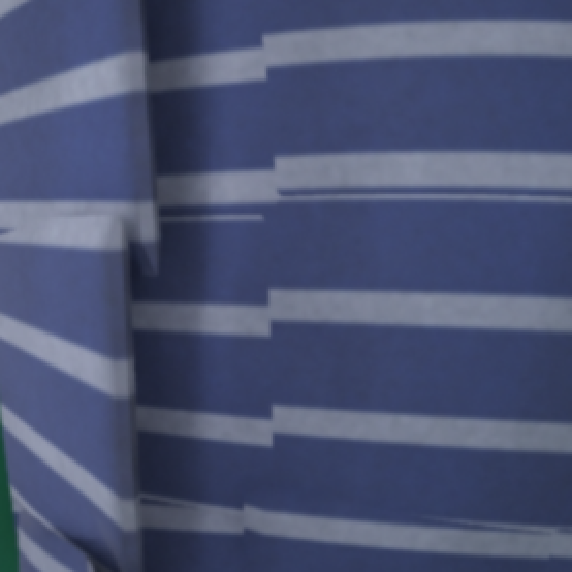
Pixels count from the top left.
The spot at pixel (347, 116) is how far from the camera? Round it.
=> about 12 cm
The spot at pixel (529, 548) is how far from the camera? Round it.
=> about 13 cm
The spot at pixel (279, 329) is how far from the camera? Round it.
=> about 13 cm
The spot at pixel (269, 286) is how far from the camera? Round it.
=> about 13 cm
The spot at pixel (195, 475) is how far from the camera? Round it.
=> about 15 cm
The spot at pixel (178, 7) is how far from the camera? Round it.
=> about 12 cm
